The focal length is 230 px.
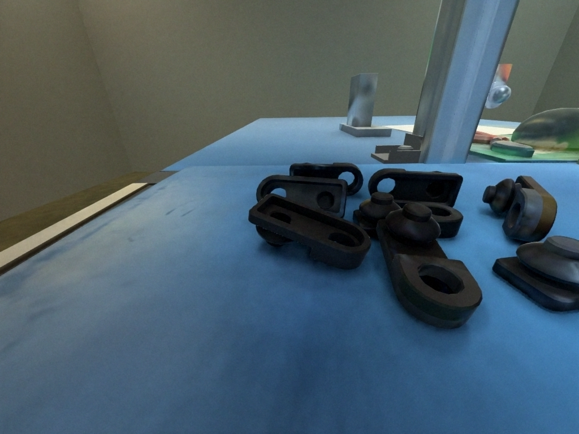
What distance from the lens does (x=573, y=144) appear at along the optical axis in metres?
0.251

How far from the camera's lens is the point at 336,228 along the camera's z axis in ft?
0.305

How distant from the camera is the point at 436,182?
0.133 metres

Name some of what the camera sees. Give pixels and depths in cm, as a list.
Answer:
- black bracket (306, 220): 9.4 cm
- red handled pliers (498, 142): 26.7 cm
- grey metal fixture (363, 124): 44.4 cm
- green mat (569, 157): 23.3 cm

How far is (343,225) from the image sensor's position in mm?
91

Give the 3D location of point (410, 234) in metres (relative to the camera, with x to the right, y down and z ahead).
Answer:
(0.042, 0.006, 0.078)

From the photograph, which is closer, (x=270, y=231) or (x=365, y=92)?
(x=270, y=231)

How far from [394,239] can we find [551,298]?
43mm

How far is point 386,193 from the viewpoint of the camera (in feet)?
0.344

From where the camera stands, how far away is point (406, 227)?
0.261 ft

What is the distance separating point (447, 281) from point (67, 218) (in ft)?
0.609

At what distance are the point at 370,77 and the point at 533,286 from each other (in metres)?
0.443

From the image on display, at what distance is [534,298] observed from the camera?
68mm

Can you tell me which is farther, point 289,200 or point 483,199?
point 483,199

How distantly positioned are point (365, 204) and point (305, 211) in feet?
0.100

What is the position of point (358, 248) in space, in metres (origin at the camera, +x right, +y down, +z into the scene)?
(0.024, 0.011, 0.078)

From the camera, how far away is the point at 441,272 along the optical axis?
0.069m

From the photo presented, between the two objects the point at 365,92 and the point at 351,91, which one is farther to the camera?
the point at 351,91
